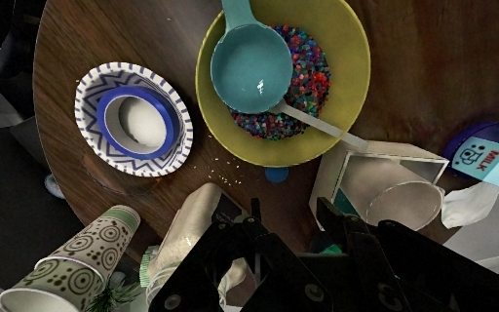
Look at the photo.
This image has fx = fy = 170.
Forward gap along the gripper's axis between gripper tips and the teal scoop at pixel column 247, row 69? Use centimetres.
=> About 6.4 cm.
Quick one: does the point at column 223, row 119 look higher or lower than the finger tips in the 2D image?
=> Higher.
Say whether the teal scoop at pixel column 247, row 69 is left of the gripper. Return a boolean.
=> True
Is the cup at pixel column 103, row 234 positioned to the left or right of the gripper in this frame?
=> Left.
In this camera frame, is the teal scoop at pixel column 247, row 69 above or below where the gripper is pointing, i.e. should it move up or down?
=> Up.
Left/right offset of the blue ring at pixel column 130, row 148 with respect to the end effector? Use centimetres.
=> Left: 20.3 cm.
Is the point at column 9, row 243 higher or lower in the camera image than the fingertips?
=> Lower.
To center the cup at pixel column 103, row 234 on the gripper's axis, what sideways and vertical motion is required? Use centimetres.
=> Left: 25.5 cm, down: 9.0 cm.
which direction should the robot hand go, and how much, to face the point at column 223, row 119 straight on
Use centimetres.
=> Left: 6.7 cm, up: 8.0 cm.
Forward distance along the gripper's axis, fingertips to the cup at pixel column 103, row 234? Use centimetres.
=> About 8.7 cm.
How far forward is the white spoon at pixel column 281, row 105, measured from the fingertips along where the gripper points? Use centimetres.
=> About 6.9 cm.
